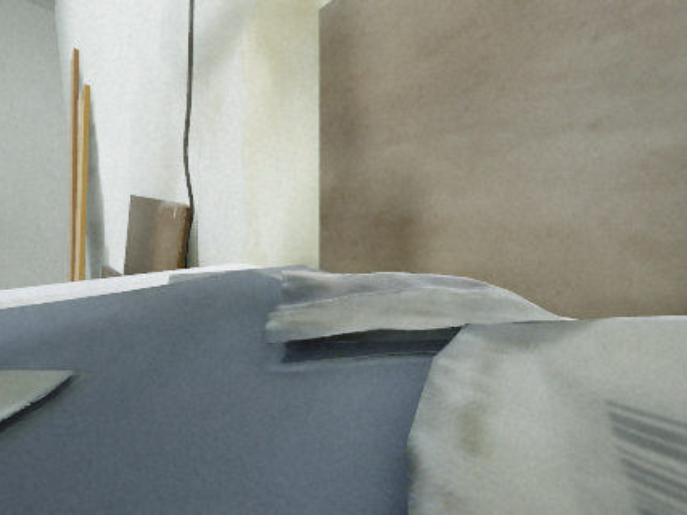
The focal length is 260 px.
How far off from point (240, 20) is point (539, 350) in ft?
1.58

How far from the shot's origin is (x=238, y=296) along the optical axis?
0.518 ft

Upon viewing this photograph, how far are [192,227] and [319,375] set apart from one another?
54.1cm

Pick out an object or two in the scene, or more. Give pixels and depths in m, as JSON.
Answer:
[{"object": "worn sandpaper", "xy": [341, 306], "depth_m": 0.106}]

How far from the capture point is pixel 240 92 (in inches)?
14.35

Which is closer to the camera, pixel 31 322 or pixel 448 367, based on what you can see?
pixel 448 367

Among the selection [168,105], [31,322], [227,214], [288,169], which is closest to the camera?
[31,322]

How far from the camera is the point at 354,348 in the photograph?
9.6 centimetres

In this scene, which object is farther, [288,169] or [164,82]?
[164,82]

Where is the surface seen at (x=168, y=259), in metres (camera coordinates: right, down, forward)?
(-0.347, 0.006, 0.514)

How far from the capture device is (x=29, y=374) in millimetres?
73

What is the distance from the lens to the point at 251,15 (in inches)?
13.10

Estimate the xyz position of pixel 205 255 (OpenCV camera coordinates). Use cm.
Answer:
(-26.1, -0.3, 49.0)

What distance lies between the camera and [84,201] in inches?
46.74

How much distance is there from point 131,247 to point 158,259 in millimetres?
271

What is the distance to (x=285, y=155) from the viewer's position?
12.24 inches

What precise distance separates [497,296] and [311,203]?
213mm

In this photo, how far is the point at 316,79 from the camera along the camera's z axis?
26.9 centimetres
